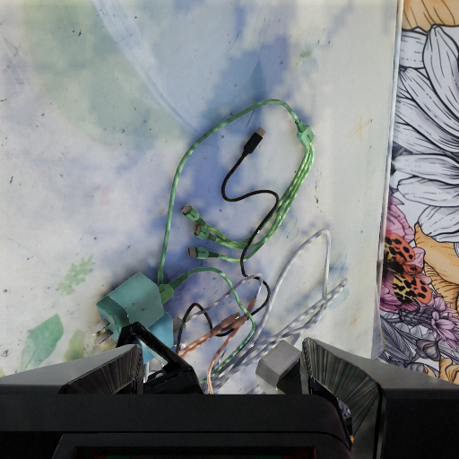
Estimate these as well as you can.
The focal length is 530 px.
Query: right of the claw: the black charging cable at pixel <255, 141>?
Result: yes
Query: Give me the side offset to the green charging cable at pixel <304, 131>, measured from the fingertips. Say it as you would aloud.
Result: right: seventy-one millimetres
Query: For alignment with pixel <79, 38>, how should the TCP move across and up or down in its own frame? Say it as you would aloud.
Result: left: eighty-seven millimetres / up: one hundred thirteen millimetres
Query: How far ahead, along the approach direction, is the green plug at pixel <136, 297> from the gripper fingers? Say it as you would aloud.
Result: two hundred thirty-six millimetres
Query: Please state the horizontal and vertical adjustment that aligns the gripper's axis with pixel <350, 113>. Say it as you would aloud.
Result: right: one hundred twenty-nine millimetres / up: fifty-six millimetres
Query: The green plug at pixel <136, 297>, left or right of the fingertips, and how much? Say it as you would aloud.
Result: left: seventy-one millimetres
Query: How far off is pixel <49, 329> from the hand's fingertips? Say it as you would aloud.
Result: two hundred seventy-one millimetres
